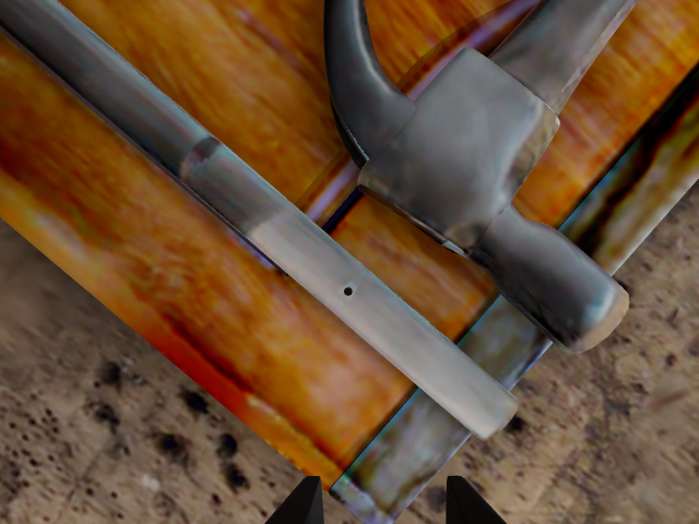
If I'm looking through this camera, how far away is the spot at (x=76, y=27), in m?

~0.178 m.

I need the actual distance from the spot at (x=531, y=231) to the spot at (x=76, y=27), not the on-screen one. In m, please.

~0.155 m.

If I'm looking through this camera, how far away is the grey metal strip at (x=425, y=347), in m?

~0.180 m.

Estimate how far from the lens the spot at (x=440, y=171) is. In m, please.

~0.158 m.

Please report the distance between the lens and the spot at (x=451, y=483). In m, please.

~0.102 m.

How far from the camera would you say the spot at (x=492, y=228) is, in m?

~0.162 m.

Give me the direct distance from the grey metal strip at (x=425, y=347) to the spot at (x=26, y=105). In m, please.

~0.153 m.

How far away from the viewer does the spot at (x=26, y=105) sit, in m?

~0.185 m.

